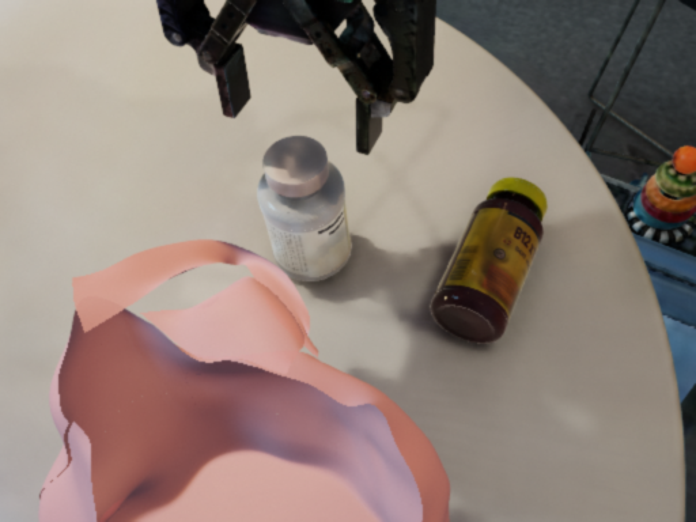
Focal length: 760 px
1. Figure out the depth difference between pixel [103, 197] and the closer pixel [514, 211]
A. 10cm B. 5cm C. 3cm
A
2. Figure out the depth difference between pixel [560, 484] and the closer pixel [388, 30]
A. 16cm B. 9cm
B
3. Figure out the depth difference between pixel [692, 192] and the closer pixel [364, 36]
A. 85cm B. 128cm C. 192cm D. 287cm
A
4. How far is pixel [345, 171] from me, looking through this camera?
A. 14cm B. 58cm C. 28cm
B
